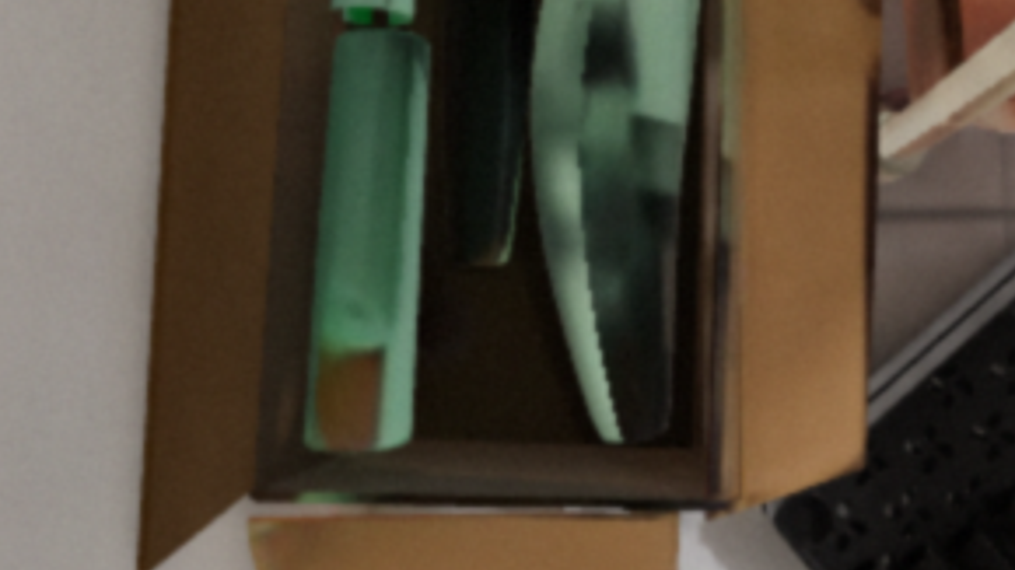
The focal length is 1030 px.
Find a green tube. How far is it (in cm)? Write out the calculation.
Location: (376, 267)
Edge pixels: (357, 450), (378, 28)
Size in the image = √((378 - 357)² + (450 - 28)²) = 423 px
Actual size ≈ 15.2 cm
Depth = focal length · actual size / size in the image = 1030 · 15.2 / 423 = 37.0 cm
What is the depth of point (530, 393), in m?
0.402
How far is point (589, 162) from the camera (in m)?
0.360
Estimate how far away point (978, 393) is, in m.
0.448
